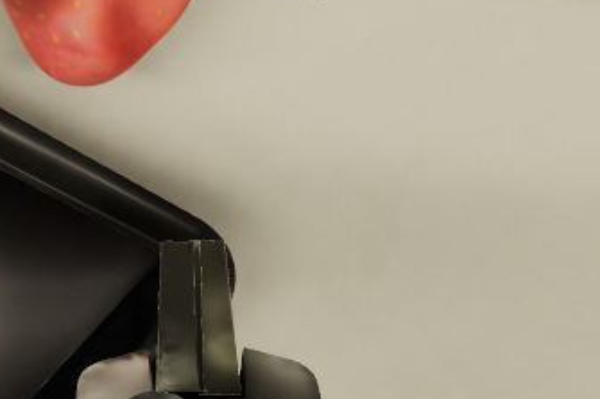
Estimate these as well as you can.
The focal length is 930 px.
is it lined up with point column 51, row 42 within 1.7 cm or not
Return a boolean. False
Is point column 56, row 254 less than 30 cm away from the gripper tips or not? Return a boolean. True
